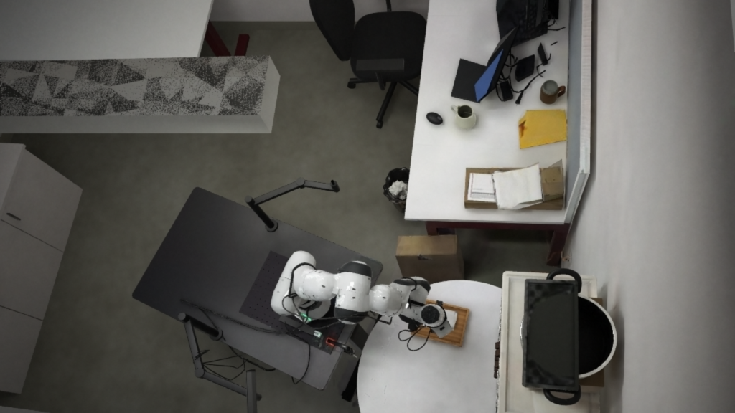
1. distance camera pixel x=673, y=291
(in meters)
1.33 m
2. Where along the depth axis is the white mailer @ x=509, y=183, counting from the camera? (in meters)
3.05 m
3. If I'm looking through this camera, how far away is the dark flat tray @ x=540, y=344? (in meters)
1.81 m
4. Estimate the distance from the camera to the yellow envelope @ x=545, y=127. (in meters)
3.22 m
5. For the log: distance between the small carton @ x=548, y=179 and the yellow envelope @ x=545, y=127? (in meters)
0.35 m
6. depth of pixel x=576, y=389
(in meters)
1.75 m
